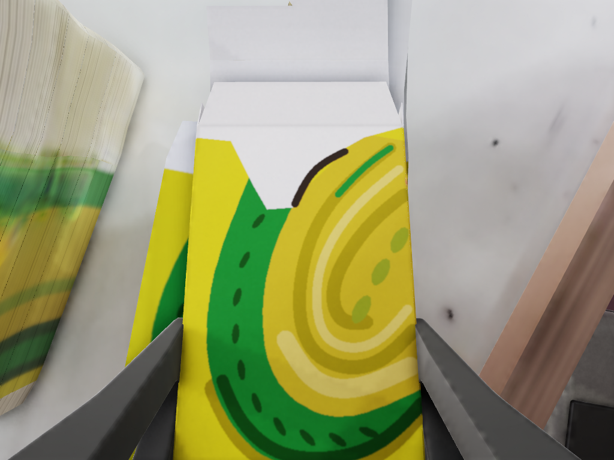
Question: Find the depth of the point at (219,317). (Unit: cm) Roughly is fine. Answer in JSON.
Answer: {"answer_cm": 11}

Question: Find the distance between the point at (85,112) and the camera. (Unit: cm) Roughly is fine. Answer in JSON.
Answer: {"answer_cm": 19}

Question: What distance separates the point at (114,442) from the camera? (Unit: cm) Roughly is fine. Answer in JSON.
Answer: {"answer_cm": 7}

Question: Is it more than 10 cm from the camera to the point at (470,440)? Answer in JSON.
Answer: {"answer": false}

